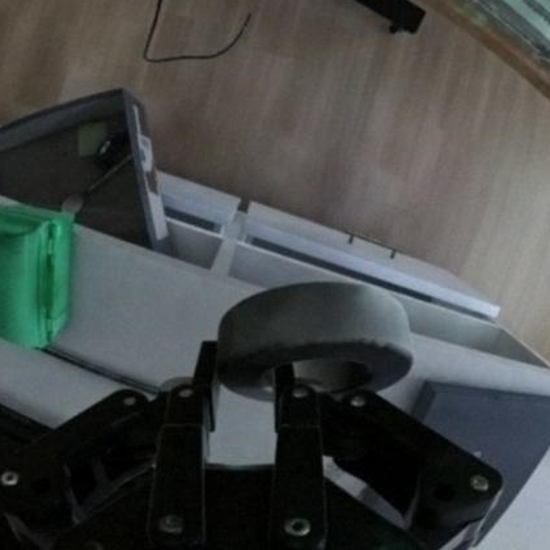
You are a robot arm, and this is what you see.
Which is farther from the spot the photo was taken from, pixel <396, 328> or the green storage box seen at <16, 290>? Answer in a sentence.
The green storage box seen at <16, 290> is further away.
Judging from the image, how far is the green storage box seen at <16, 290> from pixel <73, 253> (meters)? Answer in a sentence.
I get 0.097 m.
depth from camera for pixel <73, 253>
Measure in meters. Tell me briefly.
Depth: 0.410 m.
If I'm looking through this camera, how far away is pixel <528, 1> (meters)? Tell me briefly.
Roughly 0.221 m from the viewpoint.
distance from camera to pixel <80, 325> (meters)? Answer in a sentence.
It's roughly 0.436 m from the lens.
is pixel <346, 36> further away than 2 m from cam
no
